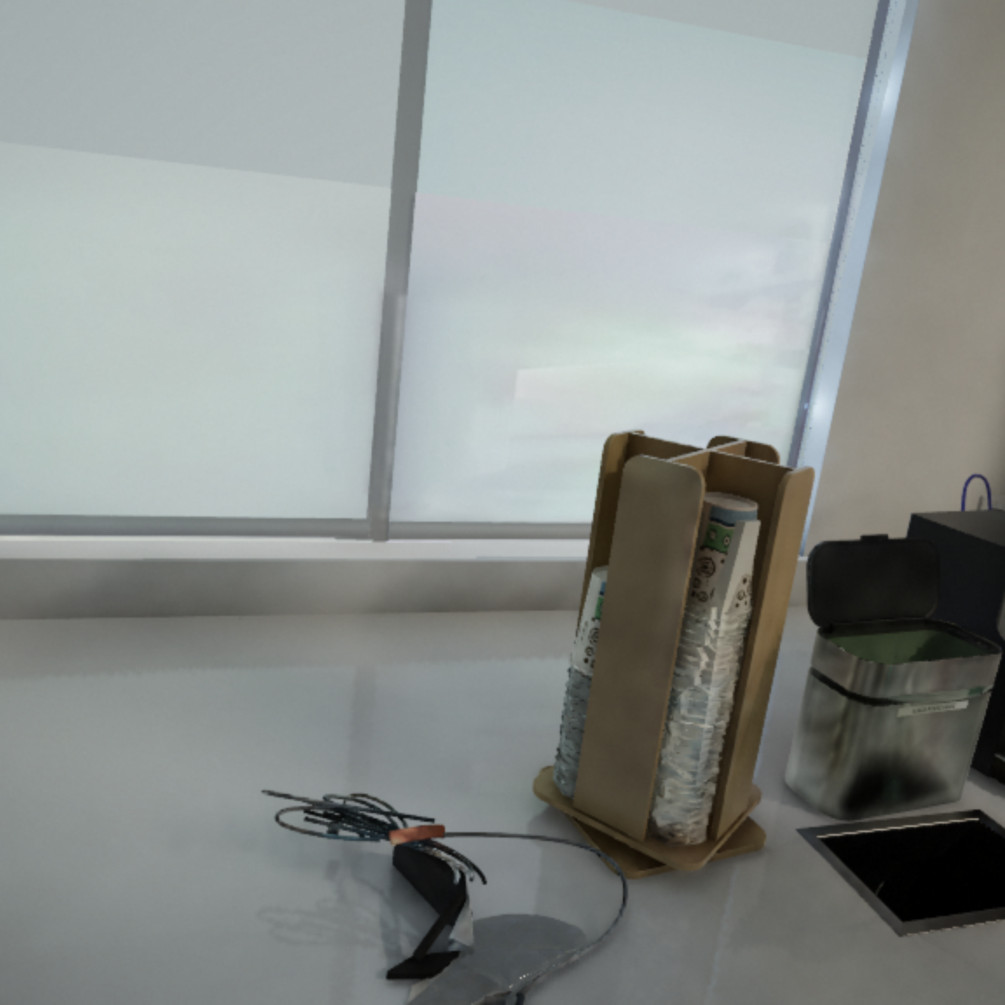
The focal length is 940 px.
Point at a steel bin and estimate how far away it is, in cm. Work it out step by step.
Location: (880, 754)
Opposite edges: (883, 814), (911, 537)
Apparent size = √((911 − 883)² + (814 − 537)²) = 278 px
Physical size ≈ 37.1 cm
Depth = focal length × physical size ÷ apparent size = 940 × 37.1 ÷ 278 = 125.4 cm
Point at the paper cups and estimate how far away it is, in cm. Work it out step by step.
Location: (681, 793)
Opposite edges: (673, 676), (734, 687)
Apparent size = √((734 − 673)² + (687 − 676)²) = 62 px
Physical size ≈ 6.9 cm
Depth = focal length × physical size ÷ apparent size = 940 × 6.9 ÷ 62 = 104.6 cm
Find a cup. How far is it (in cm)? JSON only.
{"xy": [717, 513], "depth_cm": 96.1}
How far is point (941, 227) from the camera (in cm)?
179.8
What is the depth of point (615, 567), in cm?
101.8
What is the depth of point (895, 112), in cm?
170.3
